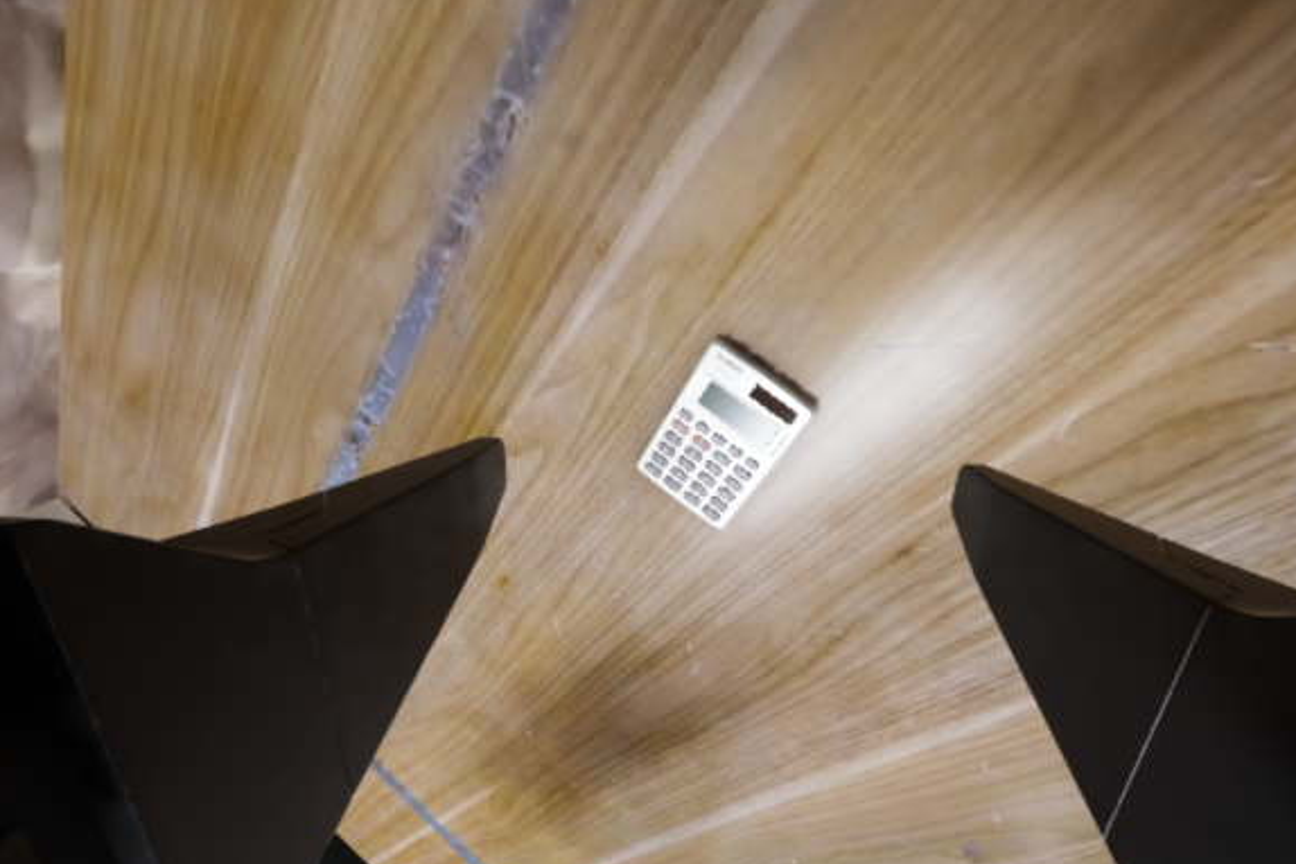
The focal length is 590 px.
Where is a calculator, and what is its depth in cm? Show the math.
Position in the image: (689, 450)
Opposite edges: (673, 399), (769, 471)
Span in pixels = √((769 − 673)² + (471 − 399)²) = 120 px
Actual span ≈ 5.7 cm
Distance from the camera = focal length × actual span / span in pixels = 590 × 5.7 / 120 = 28.0 cm
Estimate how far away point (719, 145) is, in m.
0.234
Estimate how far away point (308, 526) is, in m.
0.068
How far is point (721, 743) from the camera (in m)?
0.374
